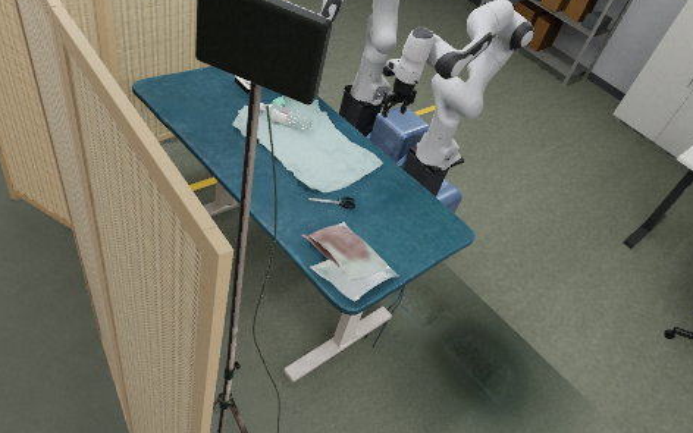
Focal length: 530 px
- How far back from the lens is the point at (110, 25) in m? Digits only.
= 2.48
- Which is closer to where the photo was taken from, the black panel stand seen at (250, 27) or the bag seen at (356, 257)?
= black panel stand
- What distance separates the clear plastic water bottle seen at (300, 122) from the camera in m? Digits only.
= 2.26
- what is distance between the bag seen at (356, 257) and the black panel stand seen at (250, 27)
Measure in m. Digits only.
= 1.03
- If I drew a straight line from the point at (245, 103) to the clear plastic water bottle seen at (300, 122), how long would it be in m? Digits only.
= 0.28
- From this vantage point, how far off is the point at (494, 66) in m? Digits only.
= 2.07
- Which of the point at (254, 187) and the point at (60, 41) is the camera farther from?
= point at (254, 187)
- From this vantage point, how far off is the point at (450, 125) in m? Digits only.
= 2.19
